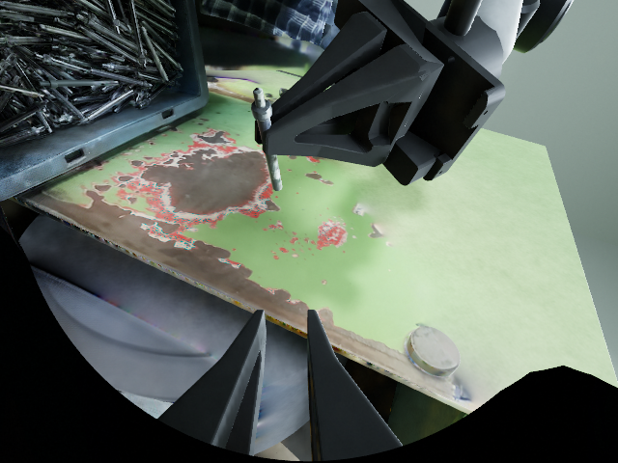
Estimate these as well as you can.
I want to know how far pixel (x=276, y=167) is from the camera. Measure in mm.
Looks like 188 millimeters.
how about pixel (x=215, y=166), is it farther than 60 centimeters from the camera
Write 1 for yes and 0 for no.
0
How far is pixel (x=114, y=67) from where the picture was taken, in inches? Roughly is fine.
That's 15 inches.
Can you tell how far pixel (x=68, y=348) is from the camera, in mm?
14 millimeters, roughly.
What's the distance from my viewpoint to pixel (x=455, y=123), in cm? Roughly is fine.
Somewhere near 18 centimeters.
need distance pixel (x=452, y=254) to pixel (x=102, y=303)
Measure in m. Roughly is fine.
Just about 0.35 meters.
